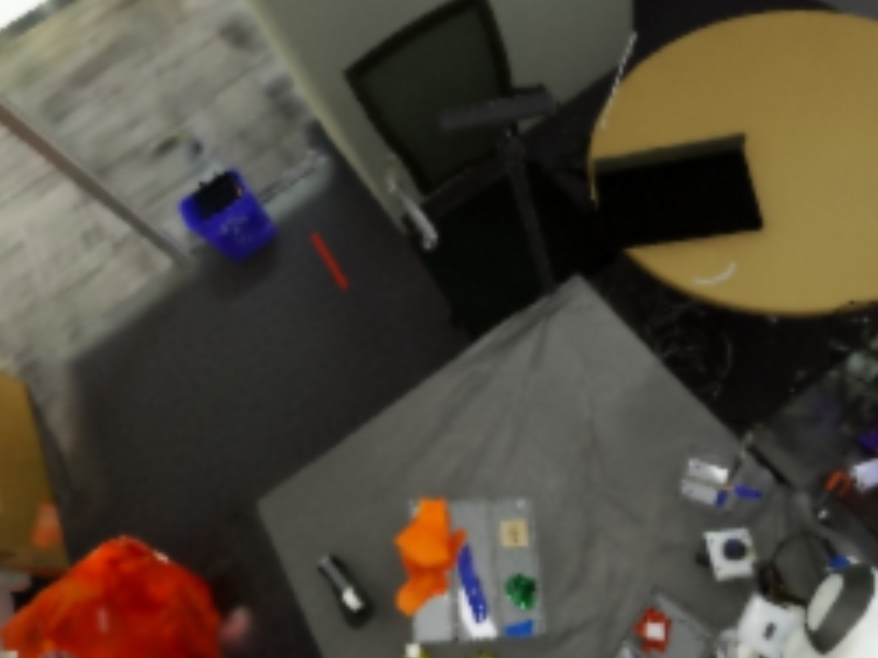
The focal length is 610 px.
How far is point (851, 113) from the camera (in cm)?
147.4
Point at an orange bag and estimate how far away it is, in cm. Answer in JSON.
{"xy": [117, 631], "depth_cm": 177.0}
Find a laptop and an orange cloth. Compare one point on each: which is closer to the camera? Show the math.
Laptop: pixel (673, 180), depth ≈ 148.6 cm
Orange cloth: pixel (435, 554), depth ≈ 113.1 cm
Comparison: 113.1 < 148.6
Closer to the camera: orange cloth
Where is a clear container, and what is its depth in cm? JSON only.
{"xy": [439, 621], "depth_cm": 112.6}
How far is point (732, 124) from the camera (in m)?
1.543
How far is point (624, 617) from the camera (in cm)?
112.3
